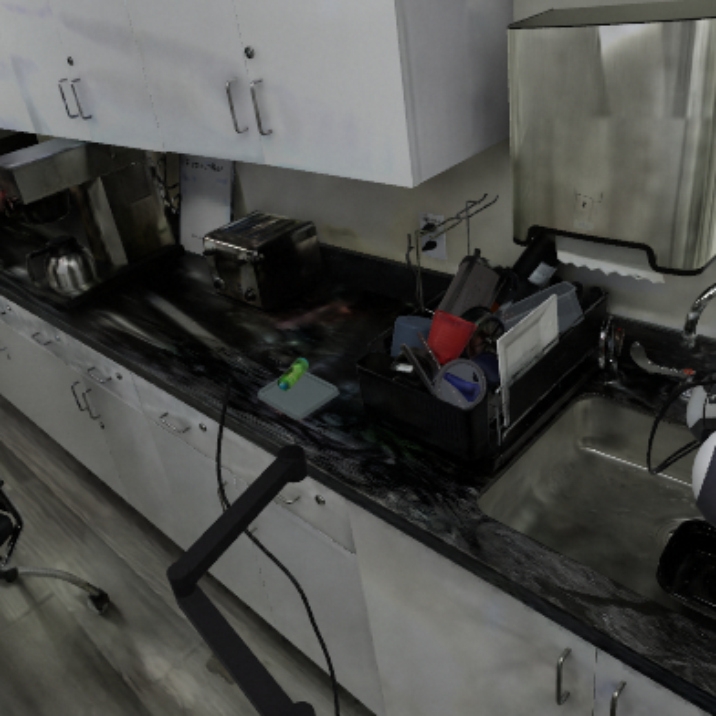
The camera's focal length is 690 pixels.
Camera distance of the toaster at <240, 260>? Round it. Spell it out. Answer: one hundred eighty-one centimetres
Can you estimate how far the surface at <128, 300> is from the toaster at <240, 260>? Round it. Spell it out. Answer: forty-seven centimetres
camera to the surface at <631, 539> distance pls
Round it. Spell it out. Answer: one hundred twenty-eight centimetres
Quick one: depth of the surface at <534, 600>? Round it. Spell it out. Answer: one hundred four centimetres
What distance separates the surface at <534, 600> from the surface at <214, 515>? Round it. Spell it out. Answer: one hundred five centimetres
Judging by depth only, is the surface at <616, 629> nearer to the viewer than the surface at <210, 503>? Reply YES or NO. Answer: YES
